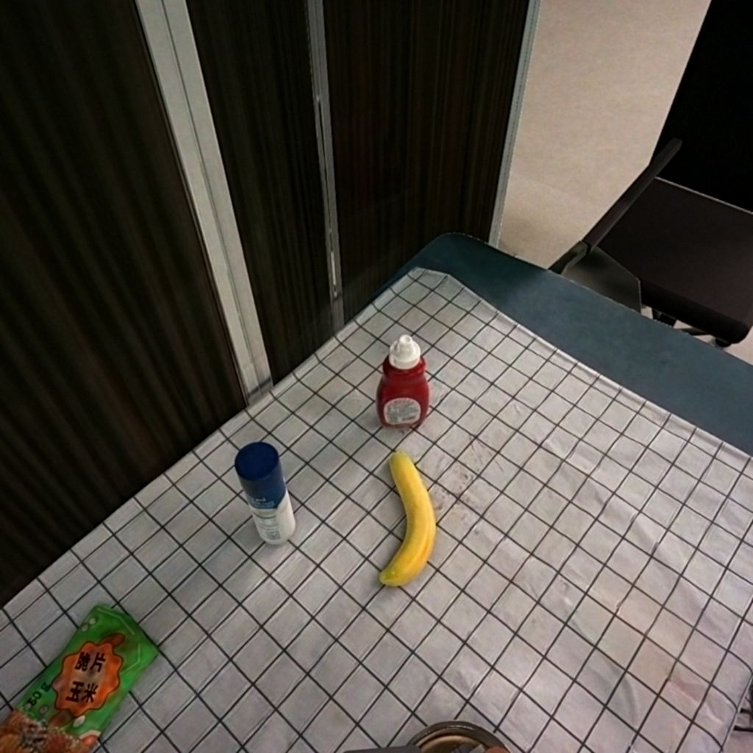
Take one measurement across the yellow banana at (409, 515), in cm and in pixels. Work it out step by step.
Real size ≈ 15.0 cm
Opposite edges: (404, 583), (414, 468)
Size in the image = sqrt((414 - 404)^2 + (583 - 468)^2) = 115 px
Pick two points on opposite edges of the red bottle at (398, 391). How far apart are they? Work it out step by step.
Real size ≈ 7.2 cm
Opposite edges: (376, 391), (429, 391)
Size in the image = 429 - 376 = 53 px
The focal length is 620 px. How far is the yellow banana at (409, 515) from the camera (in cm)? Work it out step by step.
Distance from the camera = focal length * real size / size in the image = 620 * 15.0 / 115 = 80.9 cm
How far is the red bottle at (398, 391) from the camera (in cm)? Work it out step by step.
Distance from the camera = focal length * real size / size in the image = 620 * 7.2 / 53 = 84.2 cm
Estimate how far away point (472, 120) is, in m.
1.343
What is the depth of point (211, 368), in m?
0.938
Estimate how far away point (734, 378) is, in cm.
94.9
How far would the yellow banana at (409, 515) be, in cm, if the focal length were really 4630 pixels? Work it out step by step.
Distance from the camera = focal length * real size / size in the image = 4630 * 15.0 / 115 = 603.9 cm
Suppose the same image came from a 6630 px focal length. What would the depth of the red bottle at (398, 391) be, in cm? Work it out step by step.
Distance from the camera = focal length * real size / size in the image = 6630 * 7.2 / 53 = 900.7 cm
